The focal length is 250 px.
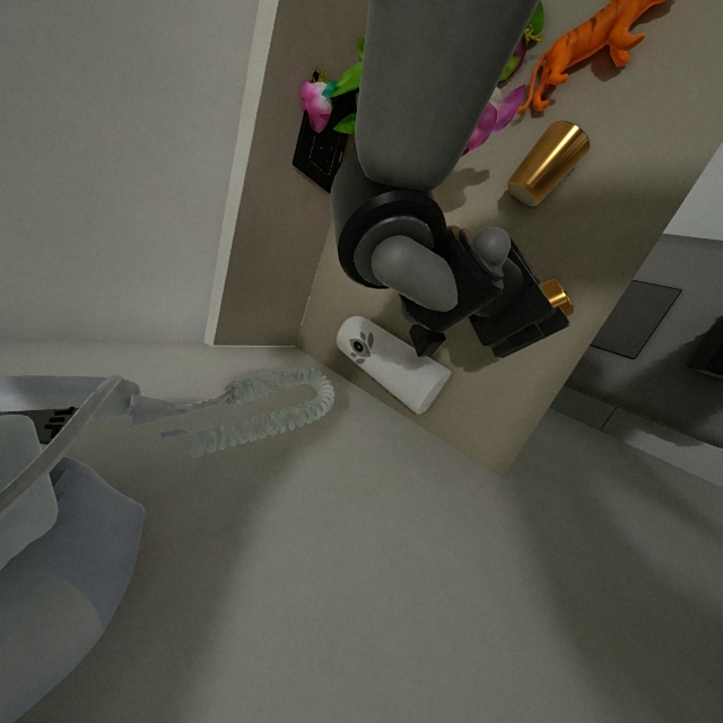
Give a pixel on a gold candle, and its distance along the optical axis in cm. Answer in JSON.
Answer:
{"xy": [566, 137], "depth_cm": 25.9}

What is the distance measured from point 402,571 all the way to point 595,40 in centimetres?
55.2

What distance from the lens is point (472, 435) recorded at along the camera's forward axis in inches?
14.60

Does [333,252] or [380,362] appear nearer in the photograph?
[380,362]

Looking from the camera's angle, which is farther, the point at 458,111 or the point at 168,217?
the point at 168,217

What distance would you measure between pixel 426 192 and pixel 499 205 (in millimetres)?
297

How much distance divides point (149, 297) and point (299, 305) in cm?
25.3

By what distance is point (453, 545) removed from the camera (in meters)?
0.218

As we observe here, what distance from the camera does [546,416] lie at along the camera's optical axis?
0.807 m

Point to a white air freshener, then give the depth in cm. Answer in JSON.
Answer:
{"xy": [416, 383], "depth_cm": 35.1}

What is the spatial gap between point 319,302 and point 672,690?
592 millimetres

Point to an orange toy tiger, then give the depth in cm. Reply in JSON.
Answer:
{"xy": [566, 49], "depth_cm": 27.2}

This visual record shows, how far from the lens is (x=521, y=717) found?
132 mm

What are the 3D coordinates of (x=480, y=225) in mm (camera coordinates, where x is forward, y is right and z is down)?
(352, 171, -195)

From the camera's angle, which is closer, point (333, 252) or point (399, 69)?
point (399, 69)

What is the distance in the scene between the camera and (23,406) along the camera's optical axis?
0.113m

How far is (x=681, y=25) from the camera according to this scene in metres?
0.246

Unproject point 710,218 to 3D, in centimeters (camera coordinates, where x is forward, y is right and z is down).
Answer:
(72.8, 103.1, -42.3)

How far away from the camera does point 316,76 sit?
361 millimetres

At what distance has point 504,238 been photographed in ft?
0.473
